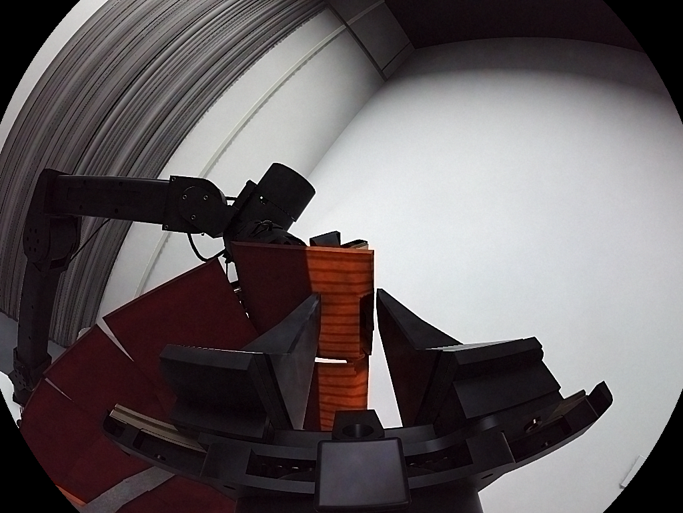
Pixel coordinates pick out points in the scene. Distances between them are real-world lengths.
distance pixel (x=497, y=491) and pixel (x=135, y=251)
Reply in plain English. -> Looks like 1.740 m.
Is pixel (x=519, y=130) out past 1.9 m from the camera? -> No.
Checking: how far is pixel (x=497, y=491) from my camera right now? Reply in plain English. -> Close to 0.346 m.
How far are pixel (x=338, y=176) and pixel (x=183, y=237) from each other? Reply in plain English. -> Around 0.920 m.
